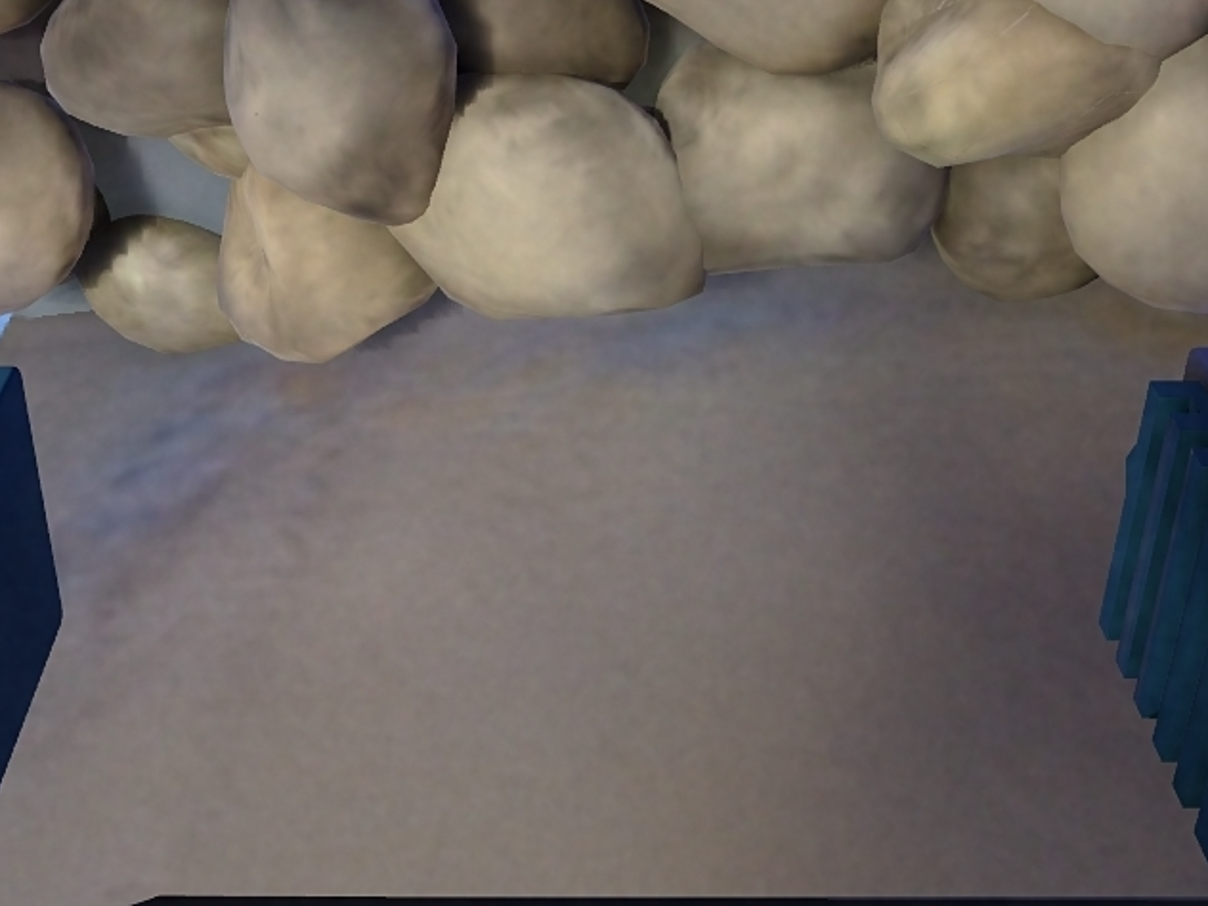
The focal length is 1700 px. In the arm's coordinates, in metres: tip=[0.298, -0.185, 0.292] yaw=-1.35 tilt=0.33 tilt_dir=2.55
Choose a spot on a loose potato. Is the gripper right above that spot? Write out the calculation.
Loose potato: at (975, 96)
Spot straight below the gripper: above the image
Offset right in the image ~ 0.030 m
Offset up in the image ~ -0.066 m
Image right, in the arm's axes = (cos(yaw), sin(yaw)) = (cos(-1.35), sin(-1.35)) = (0.219, -0.976)
Image up, in the arm's axes = (-sin(yaw), cos(yaw)) = (0.976, 0.219)
Move = offset right * image right + offset up * image up = 0.030 * (0.219, -0.976) + (-0.066) * (0.976, 0.219) = (-0.058, -0.044) m
New position = tip + move = (0.298, -0.185) + (-0.058, -0.044) = (0.240, -0.229) m
Distance to move = sqrt((-0.058)**2 + (-0.044)**2) = 0.073 m
Lined up (within 0.02 m)? 0.073 >= 0.02, so no
